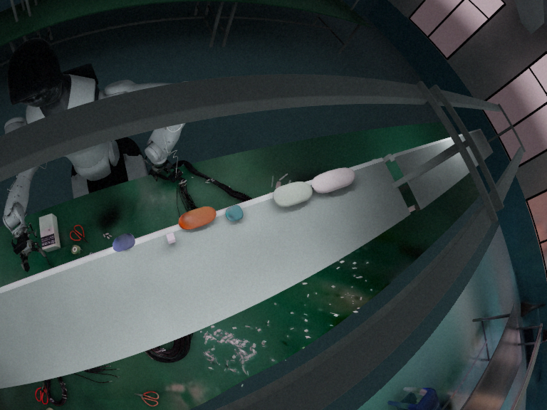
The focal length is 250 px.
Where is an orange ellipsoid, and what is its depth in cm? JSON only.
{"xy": [194, 219], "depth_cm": 73.2}
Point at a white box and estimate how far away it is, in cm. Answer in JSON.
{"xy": [47, 225], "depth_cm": 85.7}
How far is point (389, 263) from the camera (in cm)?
155.7
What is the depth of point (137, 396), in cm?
79.6
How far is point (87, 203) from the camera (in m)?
1.031
